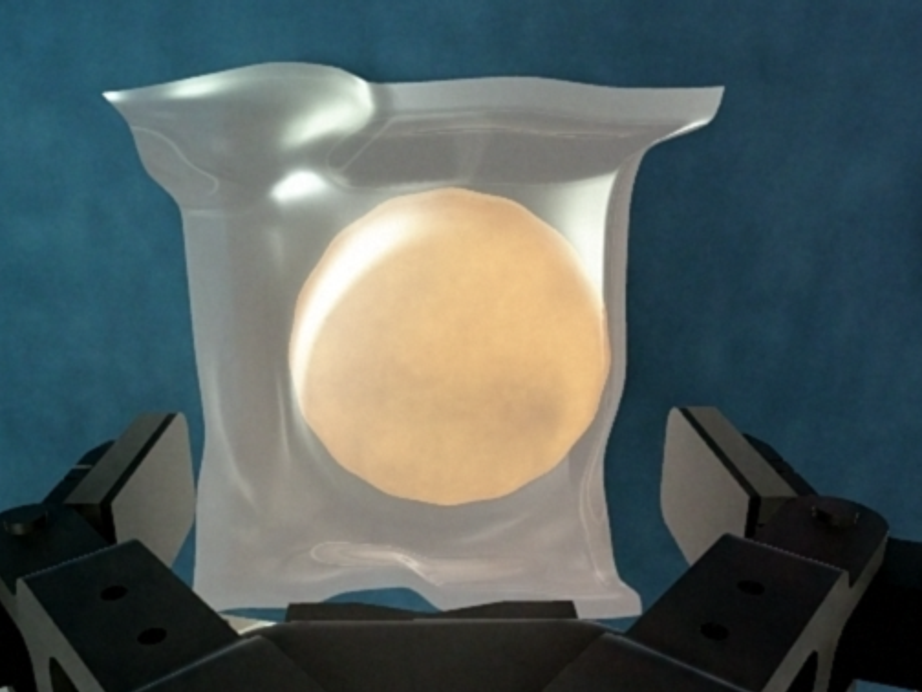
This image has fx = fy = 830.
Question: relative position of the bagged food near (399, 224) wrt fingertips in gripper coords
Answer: left 5 millimeters, up 38 millimeters and forward 21 millimeters

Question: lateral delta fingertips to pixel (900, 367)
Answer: right 116 millimeters

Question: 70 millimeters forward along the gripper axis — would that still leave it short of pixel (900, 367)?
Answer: no

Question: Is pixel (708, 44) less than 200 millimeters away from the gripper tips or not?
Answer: yes

